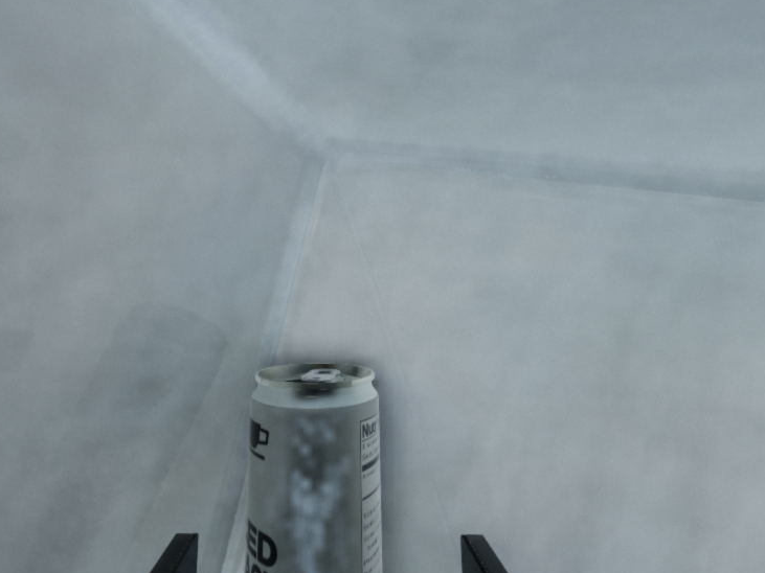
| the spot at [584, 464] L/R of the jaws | Right. |
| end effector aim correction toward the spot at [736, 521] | Right by 0.151 m, then up by 0.000 m. |
